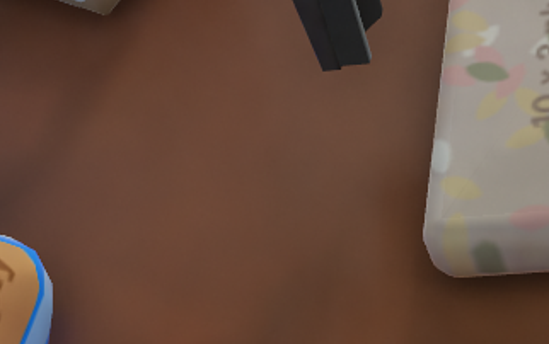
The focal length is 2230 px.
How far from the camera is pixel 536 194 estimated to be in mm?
515

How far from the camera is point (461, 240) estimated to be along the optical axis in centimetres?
51.7

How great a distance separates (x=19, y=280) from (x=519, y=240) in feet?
0.40

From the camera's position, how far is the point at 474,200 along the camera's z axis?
1.704 ft

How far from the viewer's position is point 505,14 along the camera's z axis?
1.816 ft

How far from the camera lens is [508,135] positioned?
0.53 metres

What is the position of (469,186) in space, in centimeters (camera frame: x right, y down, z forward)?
(4.6, 0.3, 52.2)

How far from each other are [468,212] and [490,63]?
0.150 ft

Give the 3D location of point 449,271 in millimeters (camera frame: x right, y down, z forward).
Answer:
(41, 24, 525)

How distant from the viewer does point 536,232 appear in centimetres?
51.1

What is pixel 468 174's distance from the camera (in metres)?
0.53

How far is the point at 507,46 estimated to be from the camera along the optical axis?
0.55m

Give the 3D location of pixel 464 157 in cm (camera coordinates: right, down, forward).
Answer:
(4.5, -0.3, 52.8)

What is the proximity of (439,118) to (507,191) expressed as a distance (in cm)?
3.2

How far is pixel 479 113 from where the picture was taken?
1.758 feet

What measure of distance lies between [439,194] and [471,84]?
0.111 ft
